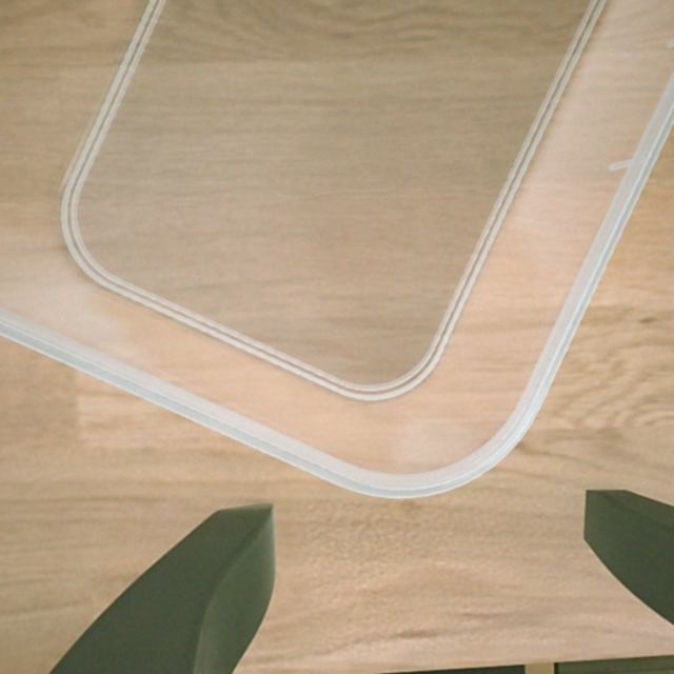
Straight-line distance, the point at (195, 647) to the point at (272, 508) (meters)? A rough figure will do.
0.05 meters
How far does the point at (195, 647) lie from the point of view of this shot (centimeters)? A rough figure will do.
7 centimeters
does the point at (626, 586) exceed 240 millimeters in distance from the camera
no
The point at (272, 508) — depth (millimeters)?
124 millimeters
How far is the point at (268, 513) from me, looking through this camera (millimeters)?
118 millimeters
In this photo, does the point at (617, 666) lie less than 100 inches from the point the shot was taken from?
yes
